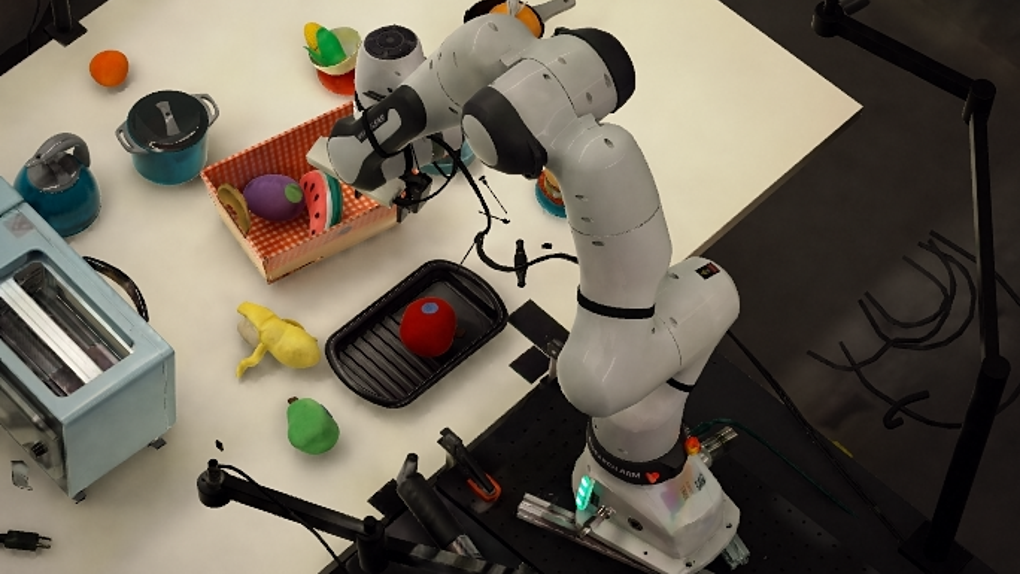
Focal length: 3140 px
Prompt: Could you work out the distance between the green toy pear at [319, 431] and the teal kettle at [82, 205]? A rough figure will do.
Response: 0.5 m

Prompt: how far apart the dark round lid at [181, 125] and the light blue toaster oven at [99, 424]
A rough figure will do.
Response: 0.5 m

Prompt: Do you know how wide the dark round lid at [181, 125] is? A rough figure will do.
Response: 0.1 m

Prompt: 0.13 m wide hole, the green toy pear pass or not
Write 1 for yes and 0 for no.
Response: 1

